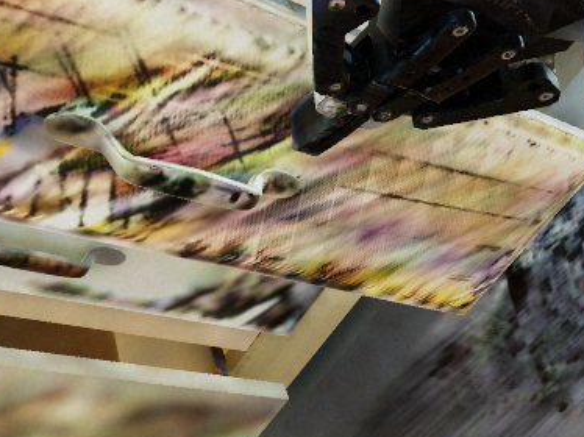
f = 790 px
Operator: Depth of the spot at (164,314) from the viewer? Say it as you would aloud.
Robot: five hundred ninety-seven millimetres
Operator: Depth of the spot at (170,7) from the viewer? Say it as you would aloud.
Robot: three hundred two millimetres
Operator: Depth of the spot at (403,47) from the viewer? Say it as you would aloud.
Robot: two hundred ninety millimetres
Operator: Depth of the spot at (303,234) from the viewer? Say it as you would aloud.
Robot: four hundred sixteen millimetres
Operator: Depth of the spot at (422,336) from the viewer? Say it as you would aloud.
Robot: seven hundred thirty millimetres
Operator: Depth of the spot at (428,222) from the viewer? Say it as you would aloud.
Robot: four hundred forty-three millimetres
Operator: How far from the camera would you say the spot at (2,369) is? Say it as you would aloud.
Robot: five hundred eighteen millimetres
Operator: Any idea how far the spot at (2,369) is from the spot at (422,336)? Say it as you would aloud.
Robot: three hundred seventy-three millimetres
